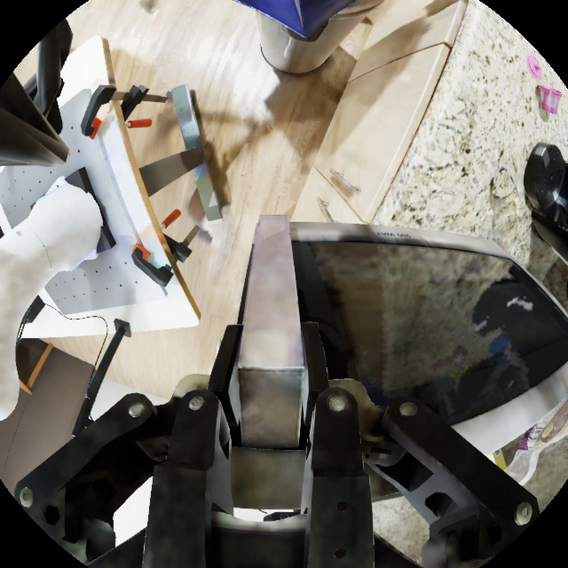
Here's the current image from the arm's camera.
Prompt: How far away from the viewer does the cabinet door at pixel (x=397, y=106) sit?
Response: 13.5 inches

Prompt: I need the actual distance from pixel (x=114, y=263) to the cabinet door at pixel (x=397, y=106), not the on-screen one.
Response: 26.4 inches

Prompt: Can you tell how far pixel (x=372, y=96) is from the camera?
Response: 18.1 inches

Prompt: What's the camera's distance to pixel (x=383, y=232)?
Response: 9.9 inches

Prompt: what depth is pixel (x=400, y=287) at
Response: 6.7 inches

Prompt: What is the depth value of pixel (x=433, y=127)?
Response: 8.5 inches

